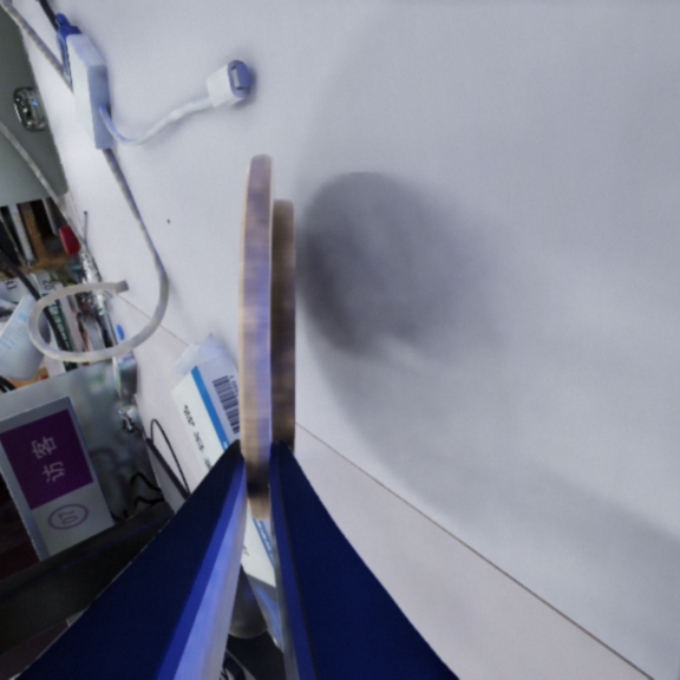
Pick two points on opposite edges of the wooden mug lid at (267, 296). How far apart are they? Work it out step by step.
Real size ≈ 8.7 cm
Opposite edges: (267, 154), (267, 519)
Size in the image = 519 - 154 = 365 px
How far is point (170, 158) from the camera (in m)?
0.27
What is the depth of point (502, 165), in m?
0.11
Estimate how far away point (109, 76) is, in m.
0.31
